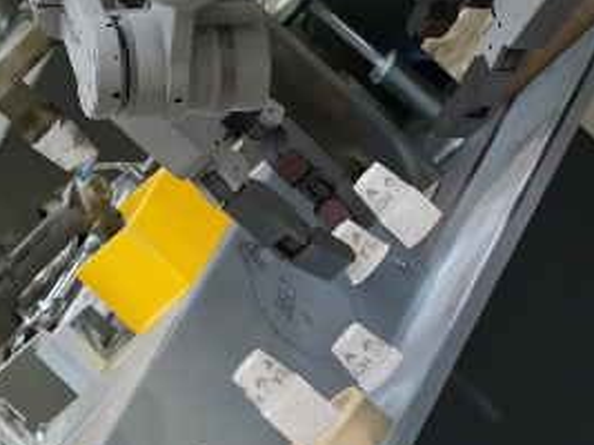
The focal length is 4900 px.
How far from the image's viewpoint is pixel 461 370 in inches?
187.33

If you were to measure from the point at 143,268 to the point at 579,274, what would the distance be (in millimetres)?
647

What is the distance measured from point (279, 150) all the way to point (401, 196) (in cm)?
33.3

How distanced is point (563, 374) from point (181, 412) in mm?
643

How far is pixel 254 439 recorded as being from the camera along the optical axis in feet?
14.368

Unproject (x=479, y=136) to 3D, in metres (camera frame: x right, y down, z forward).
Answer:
(0.183, -0.086, 4.926)

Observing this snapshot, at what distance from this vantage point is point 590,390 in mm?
4877

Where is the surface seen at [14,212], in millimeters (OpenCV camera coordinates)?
(-310, -11, 5386)

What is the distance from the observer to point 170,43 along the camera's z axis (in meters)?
4.065

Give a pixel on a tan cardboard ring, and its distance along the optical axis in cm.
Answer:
(357, 437), 428.9 cm

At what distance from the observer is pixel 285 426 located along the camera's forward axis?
14.142 ft

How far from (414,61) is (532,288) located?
1.394 ft

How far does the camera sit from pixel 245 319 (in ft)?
14.654

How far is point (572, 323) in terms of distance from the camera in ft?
16.146

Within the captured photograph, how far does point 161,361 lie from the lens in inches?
171.50
